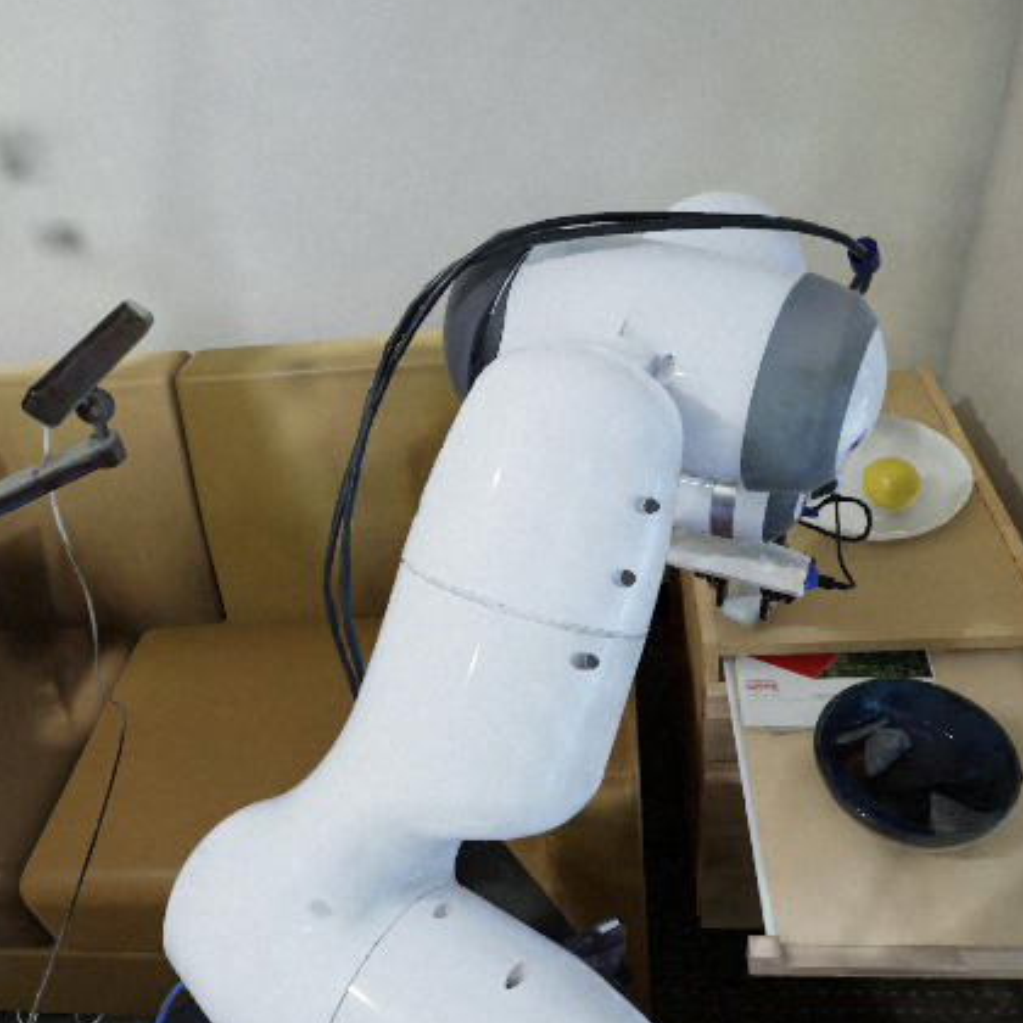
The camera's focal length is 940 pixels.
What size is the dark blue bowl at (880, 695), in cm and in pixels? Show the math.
Real span ≈ 18.7 cm
Edges: (816, 764), (1020, 764)
Apparent span = 1020 − 816 = 204 px
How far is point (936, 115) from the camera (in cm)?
138.3
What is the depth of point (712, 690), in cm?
110.9
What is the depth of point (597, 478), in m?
0.35
